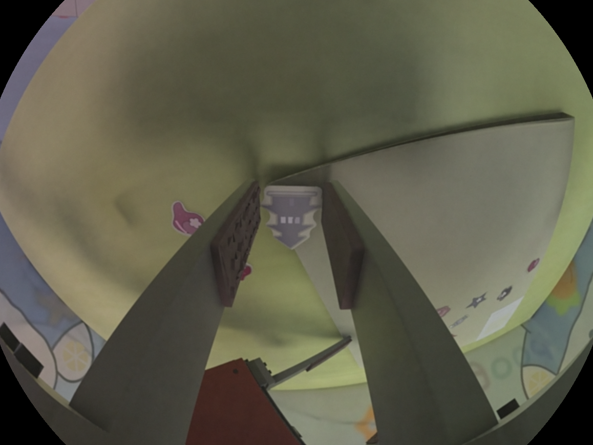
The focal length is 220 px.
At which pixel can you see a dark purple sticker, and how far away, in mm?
(293,222), 101 mm

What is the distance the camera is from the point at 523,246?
122 mm

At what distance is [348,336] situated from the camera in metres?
0.202

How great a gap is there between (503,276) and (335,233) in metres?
0.209

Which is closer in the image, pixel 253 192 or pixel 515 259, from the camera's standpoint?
pixel 253 192

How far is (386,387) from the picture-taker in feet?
0.085

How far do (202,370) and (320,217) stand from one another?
0.098 metres

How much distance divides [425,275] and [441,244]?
0.030 metres

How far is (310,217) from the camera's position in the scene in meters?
0.100

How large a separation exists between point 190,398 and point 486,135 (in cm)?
15.6

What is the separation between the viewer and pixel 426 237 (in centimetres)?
12.4

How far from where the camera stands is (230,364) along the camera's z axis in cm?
14.5

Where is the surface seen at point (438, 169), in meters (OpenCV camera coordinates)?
(0.075, -0.028, 0.098)

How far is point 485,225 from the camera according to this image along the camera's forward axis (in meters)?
0.114

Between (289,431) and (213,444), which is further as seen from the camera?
(289,431)

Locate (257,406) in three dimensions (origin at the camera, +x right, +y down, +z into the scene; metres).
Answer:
(-0.029, 0.135, 0.121)

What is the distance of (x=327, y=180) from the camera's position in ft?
0.354
